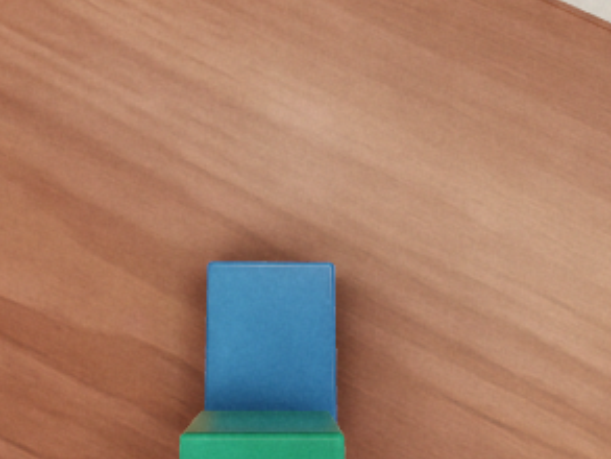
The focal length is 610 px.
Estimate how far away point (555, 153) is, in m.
0.160
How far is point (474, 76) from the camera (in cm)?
16.4
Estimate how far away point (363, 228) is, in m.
0.157
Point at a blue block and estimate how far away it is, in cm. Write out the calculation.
Location: (274, 372)
Opposite edges: (206, 342), (335, 342)
Apparent size = 335 - 206 = 129 px
Actual size ≈ 2.9 cm
Distance = focal length * actual size / apparent size = 610 * 2.9 / 129 = 13.7 cm
